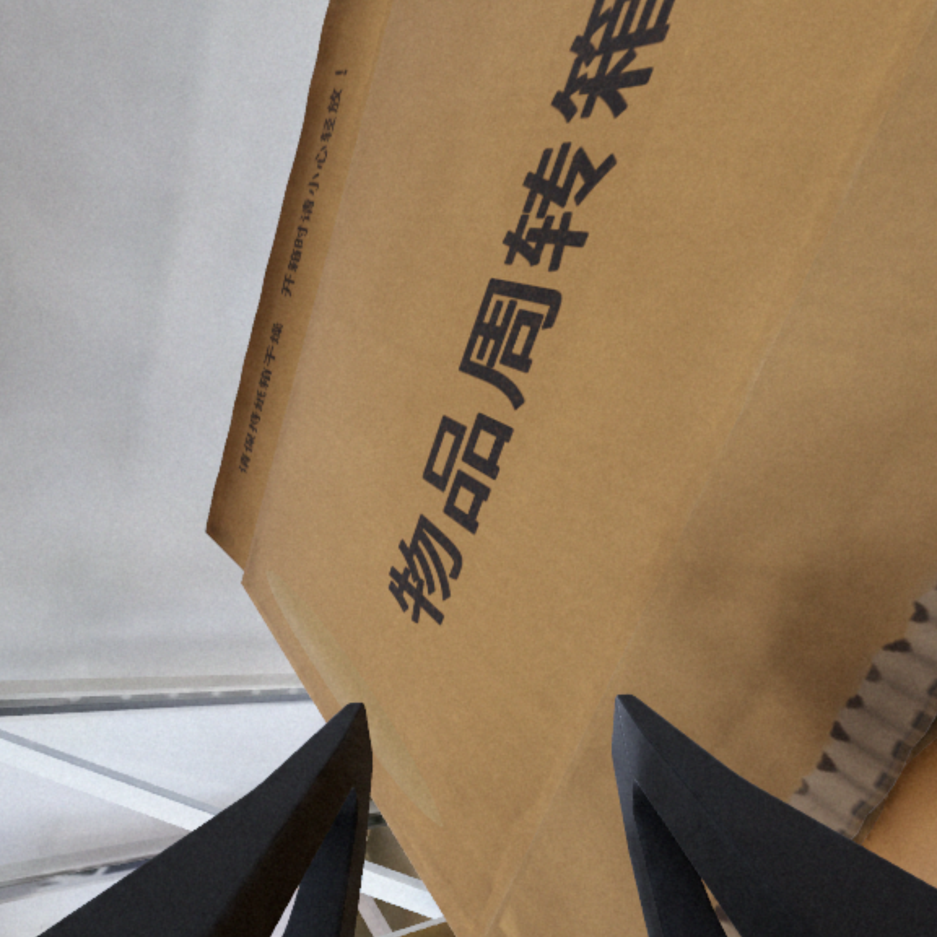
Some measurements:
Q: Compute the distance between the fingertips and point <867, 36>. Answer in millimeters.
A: 165 mm
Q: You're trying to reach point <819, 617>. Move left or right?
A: right
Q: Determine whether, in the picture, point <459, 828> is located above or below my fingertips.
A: below
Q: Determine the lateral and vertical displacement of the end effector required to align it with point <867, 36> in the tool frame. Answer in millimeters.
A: 79 mm right, 116 mm up
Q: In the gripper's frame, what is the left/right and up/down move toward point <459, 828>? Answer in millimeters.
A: 5 mm left, 102 mm down
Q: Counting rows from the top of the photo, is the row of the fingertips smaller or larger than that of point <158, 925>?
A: smaller
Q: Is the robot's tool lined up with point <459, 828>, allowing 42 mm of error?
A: no
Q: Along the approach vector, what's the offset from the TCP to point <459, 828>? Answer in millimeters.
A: 61 mm
